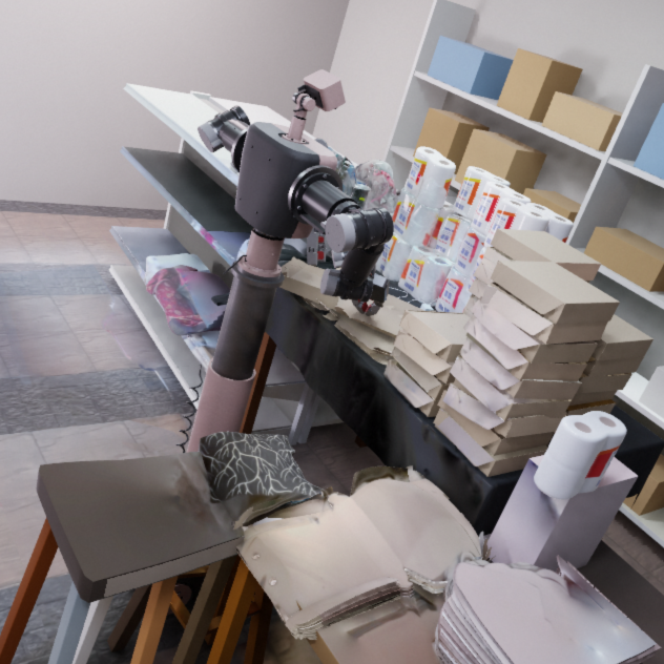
Which of these two is further from the camera: the spot at <566, 648>, the spot at <414, 293>? the spot at <414, 293>
Work out whether the paper roll pack at <592, 456> or the spot at <658, 171> is the more distant one. the spot at <658, 171>
Report the point-to-point distance between the paper roll pack at <592, 456> and the spot at <414, 293>. 1.43 m
am i right that the spot at <118, 587> is further from camera than the spot at <74, 320>
Answer yes or no. no
